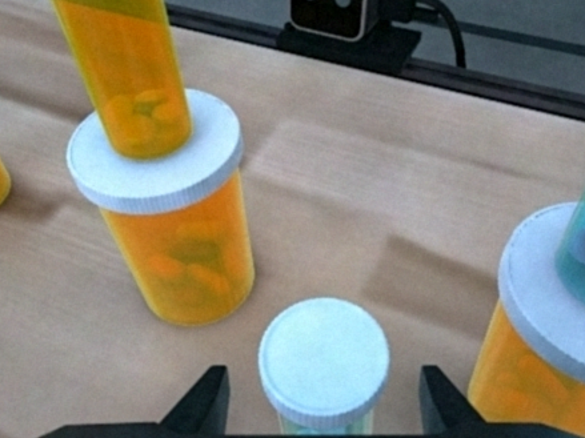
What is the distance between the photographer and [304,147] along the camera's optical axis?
0.248 metres

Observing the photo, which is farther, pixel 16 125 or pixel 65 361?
pixel 16 125

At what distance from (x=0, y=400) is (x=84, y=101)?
0.153 meters

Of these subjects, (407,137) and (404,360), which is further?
(407,137)

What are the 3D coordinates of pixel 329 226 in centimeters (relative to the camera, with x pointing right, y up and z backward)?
(1.5, -0.3, -21.5)

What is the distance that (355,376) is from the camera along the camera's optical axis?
107 mm

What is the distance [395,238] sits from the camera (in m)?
0.209

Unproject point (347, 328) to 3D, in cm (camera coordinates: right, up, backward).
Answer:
(1.1, -2.3, -11.4)

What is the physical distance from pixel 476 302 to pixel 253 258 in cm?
8.1

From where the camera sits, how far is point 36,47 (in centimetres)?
31.6

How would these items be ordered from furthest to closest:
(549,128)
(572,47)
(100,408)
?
(572,47)
(549,128)
(100,408)

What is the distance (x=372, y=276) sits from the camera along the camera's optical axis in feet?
0.651

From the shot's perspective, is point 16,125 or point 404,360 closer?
point 404,360

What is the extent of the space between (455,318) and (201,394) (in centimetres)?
9.3

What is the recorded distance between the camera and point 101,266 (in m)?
0.210

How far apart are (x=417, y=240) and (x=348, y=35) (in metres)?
0.124

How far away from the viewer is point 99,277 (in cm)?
20.6

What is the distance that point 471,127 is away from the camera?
250 millimetres

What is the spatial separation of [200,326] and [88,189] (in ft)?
0.221

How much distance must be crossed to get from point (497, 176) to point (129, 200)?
6.11 inches

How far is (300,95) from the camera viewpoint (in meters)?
0.274

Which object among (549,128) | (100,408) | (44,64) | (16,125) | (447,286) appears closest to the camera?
(100,408)

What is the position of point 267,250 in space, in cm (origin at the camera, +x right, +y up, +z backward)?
(-0.9, -1.2, -20.9)
